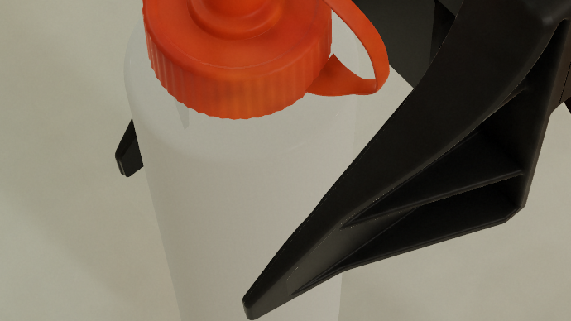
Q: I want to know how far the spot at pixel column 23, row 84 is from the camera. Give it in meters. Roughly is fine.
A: 0.52
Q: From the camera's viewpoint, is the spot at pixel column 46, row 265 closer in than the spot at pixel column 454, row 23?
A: No
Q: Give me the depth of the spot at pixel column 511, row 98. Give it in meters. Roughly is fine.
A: 0.31
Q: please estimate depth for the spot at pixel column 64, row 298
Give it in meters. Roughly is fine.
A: 0.47
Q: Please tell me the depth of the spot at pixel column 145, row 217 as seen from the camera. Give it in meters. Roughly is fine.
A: 0.49
